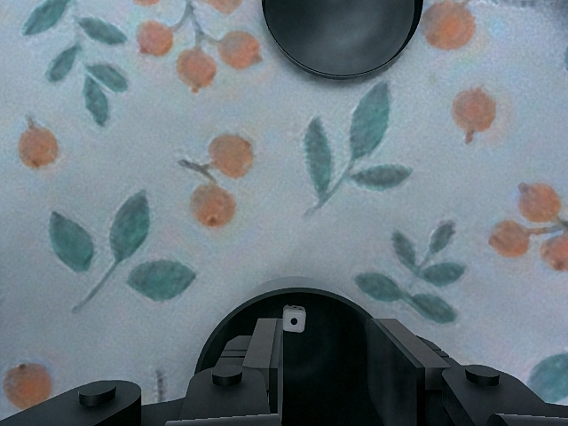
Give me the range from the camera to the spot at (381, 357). Roughly 92 mm from the viewpoint.
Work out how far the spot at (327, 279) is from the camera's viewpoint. Its depth is about 208 mm.
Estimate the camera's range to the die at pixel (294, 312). Roughly 193 mm from the viewpoint.
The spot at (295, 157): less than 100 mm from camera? nope
